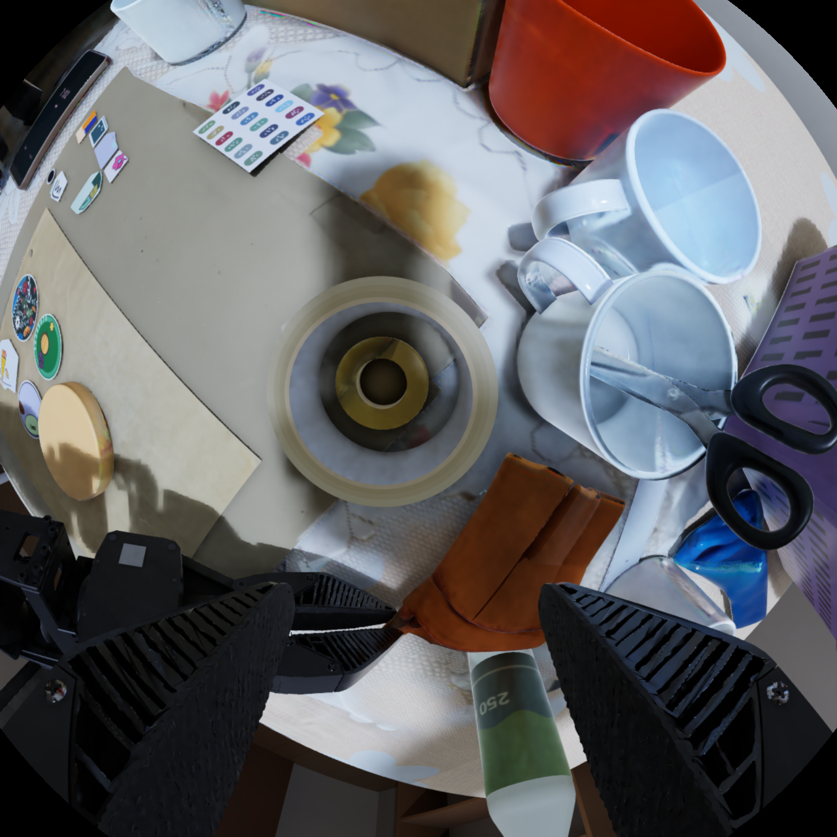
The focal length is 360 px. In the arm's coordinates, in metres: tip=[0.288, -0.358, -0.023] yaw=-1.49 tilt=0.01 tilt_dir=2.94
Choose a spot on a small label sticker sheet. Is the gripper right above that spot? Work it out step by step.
Small label sticker sheet: at (269, 105)
Going straight down, the gripper lands at: (417, 481)
Offset right in the image ≈ -0.093 m
Offset up in the image ≈ 0.216 m
Image right, in the arm's axes = (cos(yaw), sin(yaw)) = (cos(-1.49), sin(-1.49)) = (0.081, -0.997)
Image up, in the arm's axes = (-sin(yaw), cos(yaw)) = (0.997, 0.081)
Move = offset right × image right + offset up × image up = -0.093 × (0.081, -0.997) + 0.216 × (0.997, 0.081) = (0.208, 0.110) m
Target = tip + move = (0.288, -0.358) + (0.208, 0.110) = (0.496, -0.248) m
Length of the move = √(0.208² + 0.110²) = 0.235 m
Lined up (within 0.02 m)? 0.235 ≥ 0.02, so no
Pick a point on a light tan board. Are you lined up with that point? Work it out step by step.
Light tan board: at (185, 454)
Going straight down, the gripper lands at: (417, 481)
Offset right in the image ≈ -0.149 m
Offset up in the image ≈ -0.007 m (measured in the arm's xy plane; from this camera angle, the point appears above the landing spot)
Image right, in the arm's axes = (cos(yaw), sin(yaw)) = (cos(-1.49), sin(-1.49)) = (0.081, -0.997)
Image up, in the arm's axes = (-sin(yaw), cos(yaw)) = (0.997, 0.081)
Move = offset right × image right + offset up × image up = -0.149 × (0.081, -0.997) + (-0.007) × (0.997, 0.081) = (-0.019, 0.148) m
Target = tip + move = (0.288, -0.358) + (-0.019, 0.148) = (0.269, -0.210) m
Length of the move = √((-0.019)² + 0.148²) = 0.149 m
Lined up (within 0.02 m)? 0.149 ≥ 0.02, so no
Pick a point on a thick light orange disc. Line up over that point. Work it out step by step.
Thick light orange disc: at (71, 427)
Going straight down, the gripper lands at: (417, 481)
Offset right in the image ≈ -0.254 m
Offset up in the image ≈ 0.014 m
Image right, in the arm's axes = (cos(yaw), sin(yaw)) = (cos(-1.49), sin(-1.49)) = (0.081, -0.997)
Image up, in the arm's axes = (-sin(yaw), cos(yaw)) = (0.997, 0.081)
Move = offset right × image right + offset up × image up = -0.254 × (0.081, -0.997) + 0.014 × (0.997, 0.081) = (-0.007, 0.254) m
Target = tip + move = (0.288, -0.358) + (-0.007, 0.254) = (0.281, -0.104) m
Length of the move = √((-0.007)² + 0.254²) = 0.254 m
Lined up before moving (within 0.02 m)? 0.254 ≥ 0.02, so no
